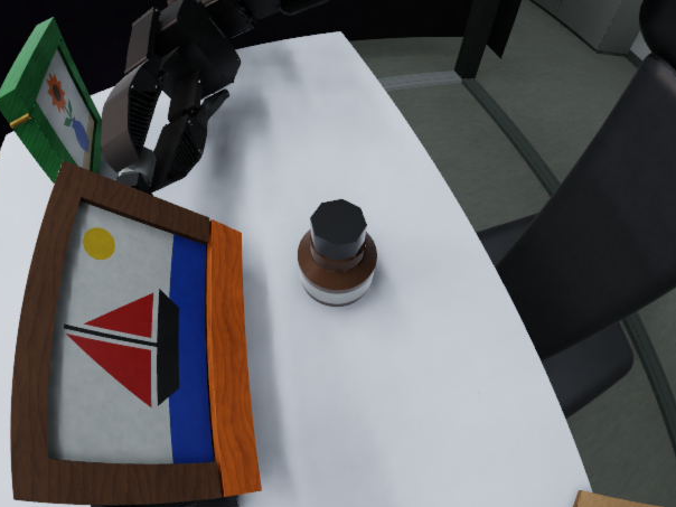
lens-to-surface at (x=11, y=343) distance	222 millimetres
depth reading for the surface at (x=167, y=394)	151 millimetres
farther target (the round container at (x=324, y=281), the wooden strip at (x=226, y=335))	the round container
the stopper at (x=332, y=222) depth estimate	204 millimetres
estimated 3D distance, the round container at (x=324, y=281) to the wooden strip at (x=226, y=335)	68 millimetres
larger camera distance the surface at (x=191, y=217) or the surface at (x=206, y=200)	the surface at (x=206, y=200)
